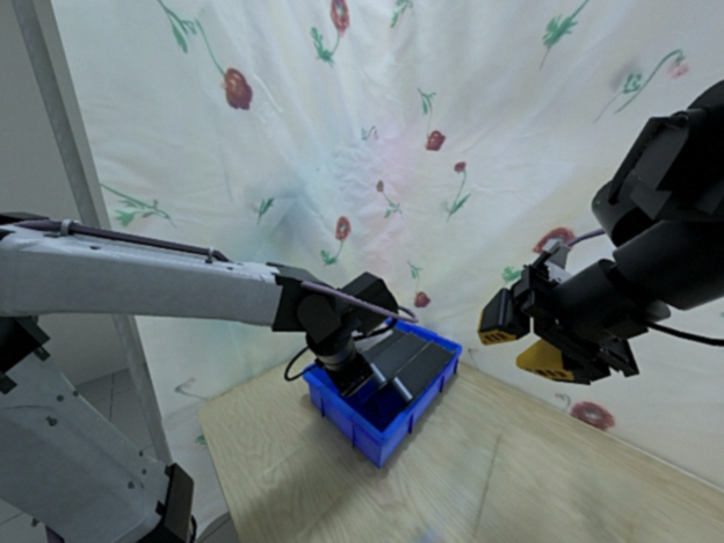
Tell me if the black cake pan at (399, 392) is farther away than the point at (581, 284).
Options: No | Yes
Yes
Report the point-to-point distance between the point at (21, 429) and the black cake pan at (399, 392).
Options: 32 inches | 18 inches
18 inches
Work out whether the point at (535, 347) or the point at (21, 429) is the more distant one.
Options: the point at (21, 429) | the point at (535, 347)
the point at (535, 347)
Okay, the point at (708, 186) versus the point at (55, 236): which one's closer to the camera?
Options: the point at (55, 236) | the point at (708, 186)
the point at (708, 186)
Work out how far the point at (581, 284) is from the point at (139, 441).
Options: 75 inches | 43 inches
75 inches
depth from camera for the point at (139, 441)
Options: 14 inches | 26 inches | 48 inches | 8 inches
48 inches
